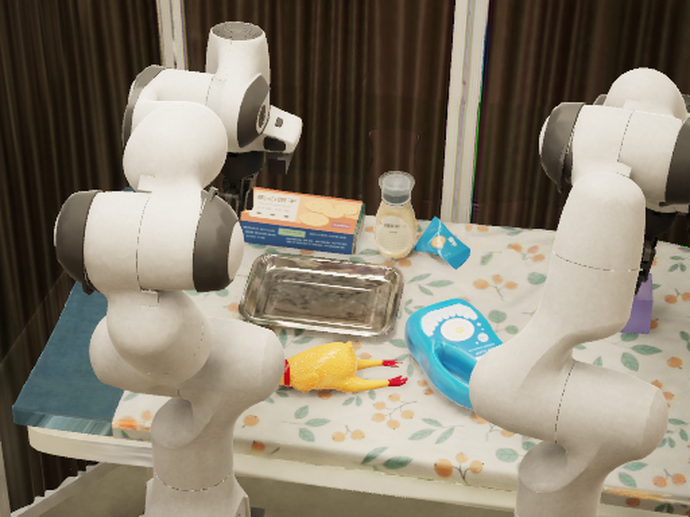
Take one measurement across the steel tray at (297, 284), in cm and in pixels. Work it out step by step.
Actual size: about 25.6 cm
Opposite edges: (245, 285), (400, 303)
Apparent size = sqrt((400 - 245)^2 + (303 - 285)^2) = 156 px
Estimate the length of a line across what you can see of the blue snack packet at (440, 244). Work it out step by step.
Actual size: about 8.9 cm
Opposite edges: (423, 232), (465, 261)
Apparent size = sqrt((465 - 423)^2 + (261 - 232)^2) = 51 px
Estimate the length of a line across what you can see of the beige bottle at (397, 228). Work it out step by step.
Actual size: about 7.1 cm
Opposite edges: (373, 228), (416, 228)
Apparent size = 416 - 373 = 43 px
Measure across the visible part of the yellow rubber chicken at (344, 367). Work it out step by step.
Actual size: about 7.4 cm
Opposite edges: (344, 343), (344, 391)
Apparent size = 391 - 343 = 48 px
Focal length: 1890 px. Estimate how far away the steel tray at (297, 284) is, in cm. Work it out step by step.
Depth = focal length * actual size / apparent size = 1890 * 25.6 / 156 = 310.2 cm
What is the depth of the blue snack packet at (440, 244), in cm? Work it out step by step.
Depth = focal length * actual size / apparent size = 1890 * 8.9 / 51 = 329.8 cm
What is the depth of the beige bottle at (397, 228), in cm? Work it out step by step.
Depth = focal length * actual size / apparent size = 1890 * 7.1 / 43 = 312.1 cm
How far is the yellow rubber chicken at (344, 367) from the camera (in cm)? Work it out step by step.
Depth = focal length * actual size / apparent size = 1890 * 7.4 / 48 = 291.4 cm
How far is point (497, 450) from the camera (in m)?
2.817
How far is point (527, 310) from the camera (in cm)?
307.9
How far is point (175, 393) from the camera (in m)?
2.447
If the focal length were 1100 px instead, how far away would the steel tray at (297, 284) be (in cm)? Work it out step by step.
Depth = focal length * actual size / apparent size = 1100 * 25.6 / 156 = 180.5 cm
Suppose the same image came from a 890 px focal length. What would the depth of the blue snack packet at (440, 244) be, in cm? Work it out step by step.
Depth = focal length * actual size / apparent size = 890 * 8.9 / 51 = 155.3 cm
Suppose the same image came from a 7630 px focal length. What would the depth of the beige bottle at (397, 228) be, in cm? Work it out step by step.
Depth = focal length * actual size / apparent size = 7630 * 7.1 / 43 = 1259.8 cm
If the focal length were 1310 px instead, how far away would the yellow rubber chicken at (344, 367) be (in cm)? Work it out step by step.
Depth = focal length * actual size / apparent size = 1310 * 7.4 / 48 = 202.0 cm
